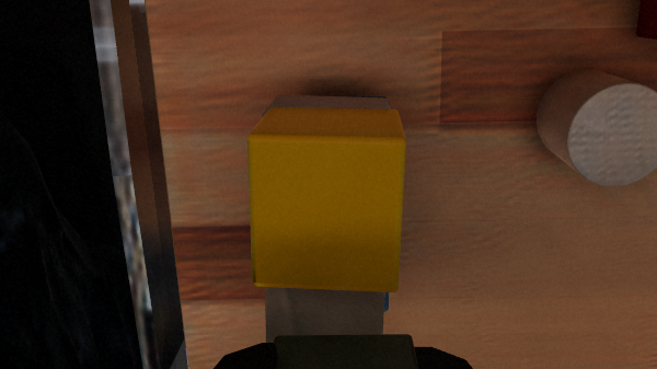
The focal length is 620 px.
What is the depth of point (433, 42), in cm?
18.9
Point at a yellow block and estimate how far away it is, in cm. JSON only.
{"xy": [300, 202], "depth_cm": 11.4}
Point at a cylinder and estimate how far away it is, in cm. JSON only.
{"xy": [579, 124], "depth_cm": 16.5}
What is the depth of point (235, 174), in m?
0.203
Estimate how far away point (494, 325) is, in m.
0.220
